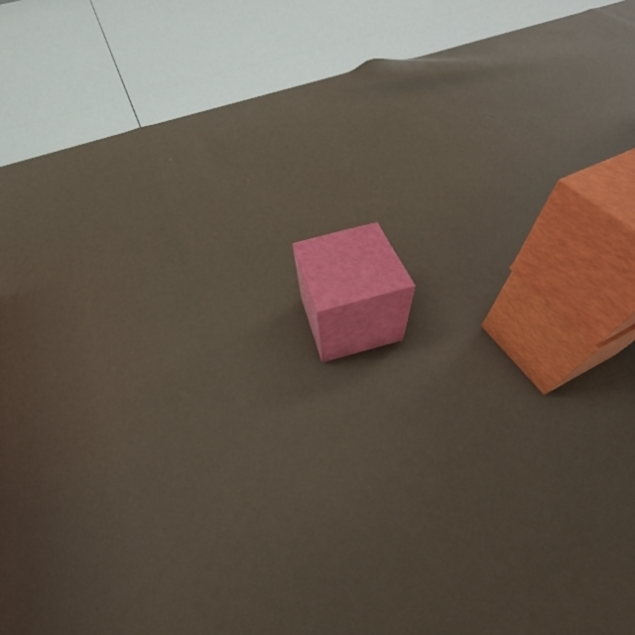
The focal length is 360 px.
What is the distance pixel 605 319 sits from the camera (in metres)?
0.174

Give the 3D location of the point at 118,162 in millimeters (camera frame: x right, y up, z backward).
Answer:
(-234, 182, -420)

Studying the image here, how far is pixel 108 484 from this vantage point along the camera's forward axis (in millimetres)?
220

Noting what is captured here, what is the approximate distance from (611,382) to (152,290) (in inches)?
13.77

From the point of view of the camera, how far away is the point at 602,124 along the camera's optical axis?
0.407 meters

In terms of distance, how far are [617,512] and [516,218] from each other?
0.239 meters

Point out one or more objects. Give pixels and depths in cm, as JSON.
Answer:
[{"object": "orange block", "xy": [557, 353], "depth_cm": 21.1}, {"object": "pink block", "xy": [362, 272], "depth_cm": 22.2}]

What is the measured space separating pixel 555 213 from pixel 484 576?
0.187 m

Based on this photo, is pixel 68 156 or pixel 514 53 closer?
pixel 68 156

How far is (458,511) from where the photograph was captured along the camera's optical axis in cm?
20.1

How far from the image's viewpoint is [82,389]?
25.7 centimetres

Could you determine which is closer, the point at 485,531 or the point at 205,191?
the point at 485,531

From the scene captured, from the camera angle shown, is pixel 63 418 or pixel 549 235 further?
pixel 63 418

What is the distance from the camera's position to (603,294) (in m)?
0.169

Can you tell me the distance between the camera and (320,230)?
335 millimetres

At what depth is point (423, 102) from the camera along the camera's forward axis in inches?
18.00

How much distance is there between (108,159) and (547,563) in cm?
54.0

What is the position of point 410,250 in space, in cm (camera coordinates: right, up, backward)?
(8.2, 5.9, -31.5)
